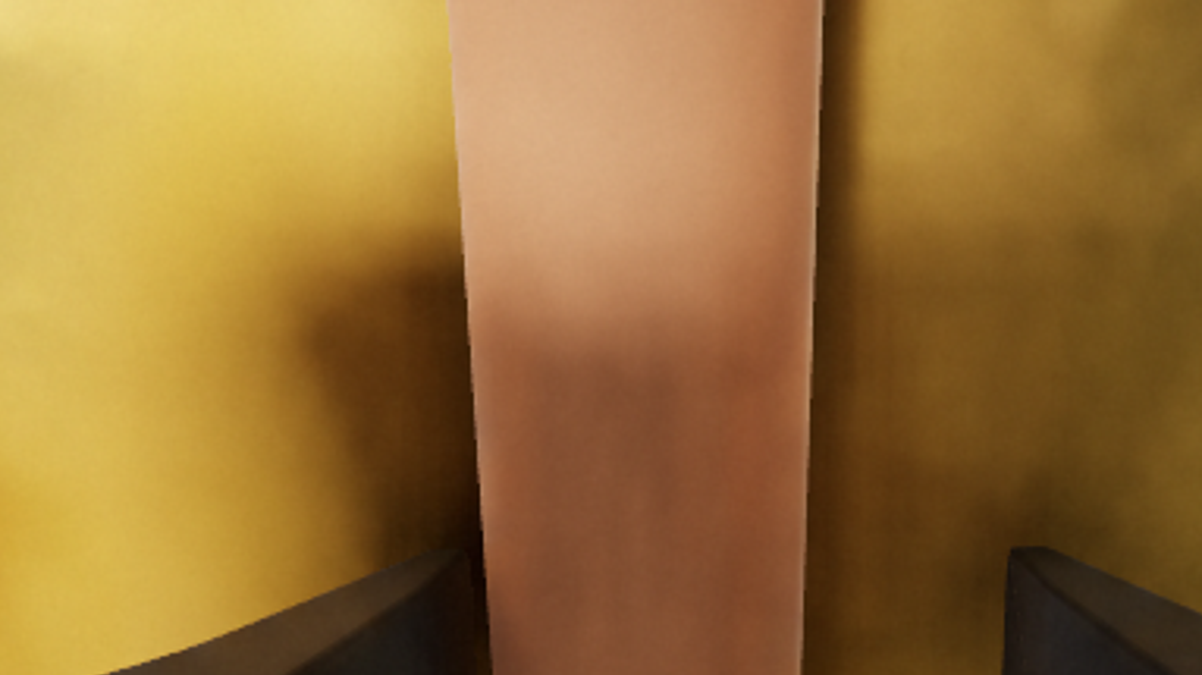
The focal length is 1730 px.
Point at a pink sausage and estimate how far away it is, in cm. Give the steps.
Position in the image: (644, 532)
Endpoints: (458, 171), (815, 171)
Apparent size = 815 − 458 = 357 px
Actual size ≈ 1.8 cm
Depth = focal length × actual size / apparent size = 1730 × 1.8 / 357 = 8.7 cm
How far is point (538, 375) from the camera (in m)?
0.087
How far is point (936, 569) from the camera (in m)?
0.113
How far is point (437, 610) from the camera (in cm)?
9.9
